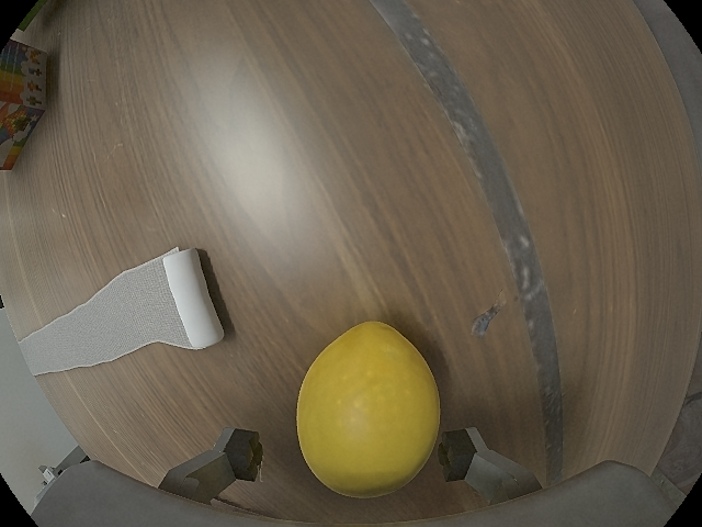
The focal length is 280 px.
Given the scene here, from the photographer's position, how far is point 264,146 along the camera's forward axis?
116 millimetres

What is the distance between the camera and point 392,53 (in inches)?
4.19

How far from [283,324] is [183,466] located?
0.262 ft

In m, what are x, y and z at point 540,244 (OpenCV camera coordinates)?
(0.097, -0.010, 0.122)

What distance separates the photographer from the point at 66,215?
122mm

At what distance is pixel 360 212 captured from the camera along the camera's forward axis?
12.1 centimetres

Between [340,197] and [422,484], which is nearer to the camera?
[340,197]

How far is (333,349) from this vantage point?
97mm

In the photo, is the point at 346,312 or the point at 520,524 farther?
the point at 346,312

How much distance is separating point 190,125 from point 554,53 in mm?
207

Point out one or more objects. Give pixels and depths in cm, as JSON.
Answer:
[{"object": "lemon", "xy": [358, 437], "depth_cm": 7.8}, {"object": "white bandage", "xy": [131, 321], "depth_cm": 13.3}]

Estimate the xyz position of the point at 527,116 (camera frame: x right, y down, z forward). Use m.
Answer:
(0.089, -0.074, 0.110)

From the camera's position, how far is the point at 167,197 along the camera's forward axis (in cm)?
12.0

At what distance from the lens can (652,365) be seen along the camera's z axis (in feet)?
0.455

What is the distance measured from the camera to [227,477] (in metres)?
0.082

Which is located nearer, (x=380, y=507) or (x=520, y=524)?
(x=520, y=524)

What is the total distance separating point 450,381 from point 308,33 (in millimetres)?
193

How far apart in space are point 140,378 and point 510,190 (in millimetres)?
247
